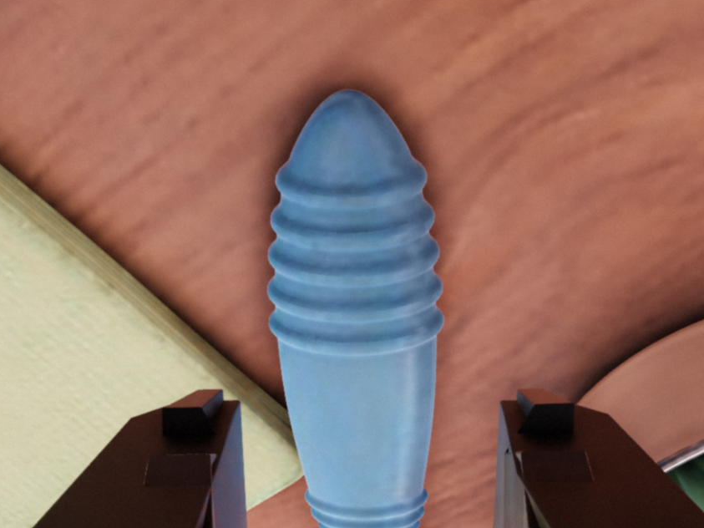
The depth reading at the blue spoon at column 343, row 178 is 11.5 cm.
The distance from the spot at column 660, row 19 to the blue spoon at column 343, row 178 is 4.5 cm.
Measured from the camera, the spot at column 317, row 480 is 14.1 cm away.
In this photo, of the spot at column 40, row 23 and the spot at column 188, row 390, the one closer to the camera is the spot at column 40, row 23.
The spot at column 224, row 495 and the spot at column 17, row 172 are 6.3 cm apart.
